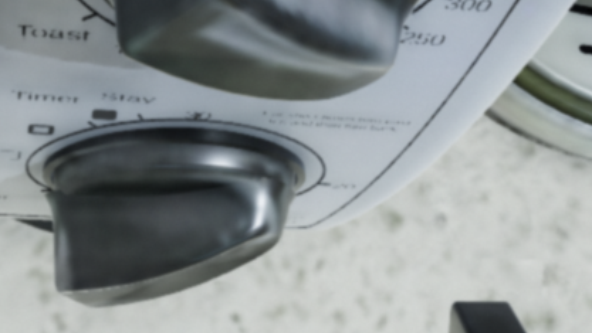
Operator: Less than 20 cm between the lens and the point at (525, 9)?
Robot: yes
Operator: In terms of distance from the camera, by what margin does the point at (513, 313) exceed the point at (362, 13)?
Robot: 2.7 cm
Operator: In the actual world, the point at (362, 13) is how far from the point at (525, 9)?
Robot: 2.7 cm
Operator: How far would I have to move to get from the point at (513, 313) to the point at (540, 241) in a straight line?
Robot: 13.0 cm
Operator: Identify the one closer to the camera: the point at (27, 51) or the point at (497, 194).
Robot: the point at (27, 51)
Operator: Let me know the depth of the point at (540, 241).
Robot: 28.5 cm
